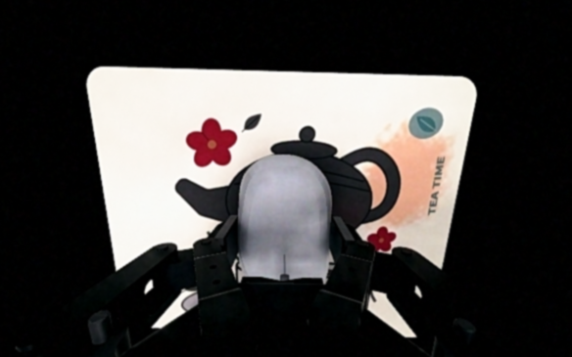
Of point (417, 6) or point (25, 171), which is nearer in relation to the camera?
point (417, 6)

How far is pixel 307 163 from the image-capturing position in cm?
12.9

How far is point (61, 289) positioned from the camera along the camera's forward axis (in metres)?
0.182

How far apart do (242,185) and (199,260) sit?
5.8 cm

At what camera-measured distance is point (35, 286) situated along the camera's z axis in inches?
7.16

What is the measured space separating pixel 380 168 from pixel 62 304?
28.6 cm

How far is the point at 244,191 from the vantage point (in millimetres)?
130

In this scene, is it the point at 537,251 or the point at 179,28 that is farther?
the point at 537,251

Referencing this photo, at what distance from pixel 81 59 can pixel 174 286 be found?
0.532 feet

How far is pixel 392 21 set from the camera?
142 millimetres

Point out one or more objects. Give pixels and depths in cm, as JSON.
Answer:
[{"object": "white mouse", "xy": [285, 226], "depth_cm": 12.4}]

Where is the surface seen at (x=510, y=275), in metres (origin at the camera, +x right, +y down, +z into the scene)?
(0.183, 0.079, 0.176)

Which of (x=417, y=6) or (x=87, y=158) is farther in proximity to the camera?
(x=87, y=158)

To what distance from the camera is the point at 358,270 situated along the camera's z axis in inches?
3.05

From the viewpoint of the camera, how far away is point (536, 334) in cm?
18.7

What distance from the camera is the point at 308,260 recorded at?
0.437ft

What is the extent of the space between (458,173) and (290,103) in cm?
13.1

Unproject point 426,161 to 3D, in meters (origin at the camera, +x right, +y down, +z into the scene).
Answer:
(0.100, -0.012, 0.157)
